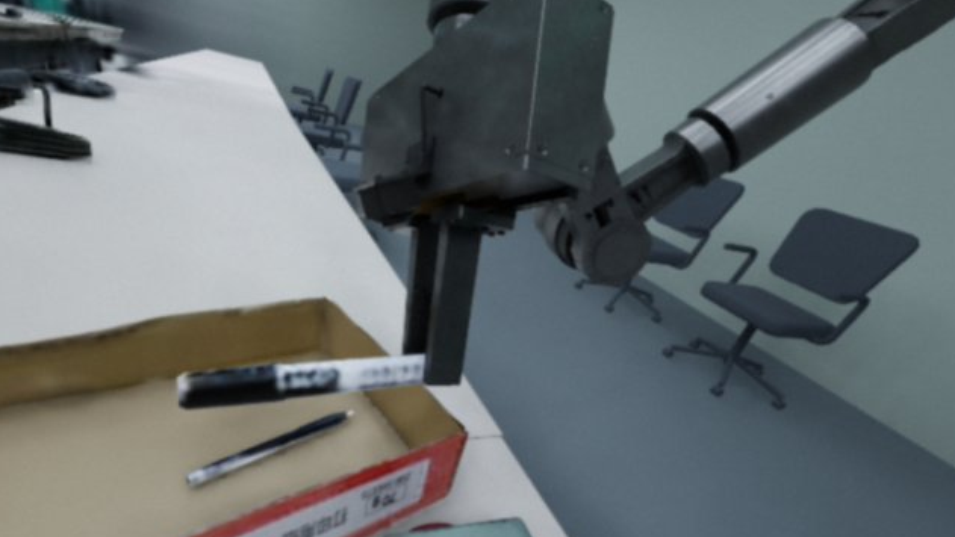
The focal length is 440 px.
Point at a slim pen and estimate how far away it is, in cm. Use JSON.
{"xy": [268, 445], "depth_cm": 35.4}
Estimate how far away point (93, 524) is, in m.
0.28
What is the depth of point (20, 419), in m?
0.33
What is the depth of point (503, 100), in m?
0.19
